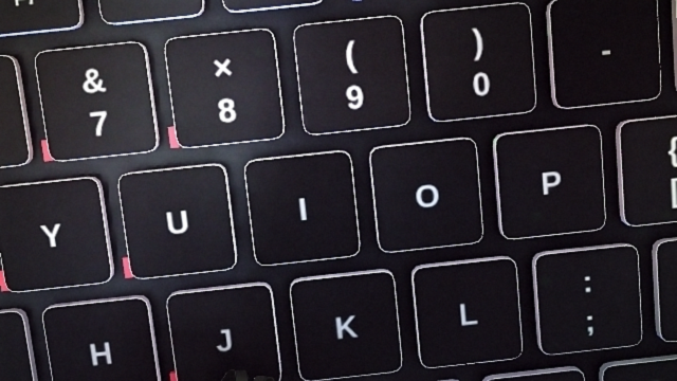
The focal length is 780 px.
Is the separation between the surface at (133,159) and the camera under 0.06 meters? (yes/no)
No

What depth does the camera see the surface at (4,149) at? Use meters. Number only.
0.109

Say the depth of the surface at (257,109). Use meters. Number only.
0.110

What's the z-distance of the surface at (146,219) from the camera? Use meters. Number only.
0.111

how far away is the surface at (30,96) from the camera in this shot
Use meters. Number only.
0.111

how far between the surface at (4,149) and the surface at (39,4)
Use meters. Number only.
0.021

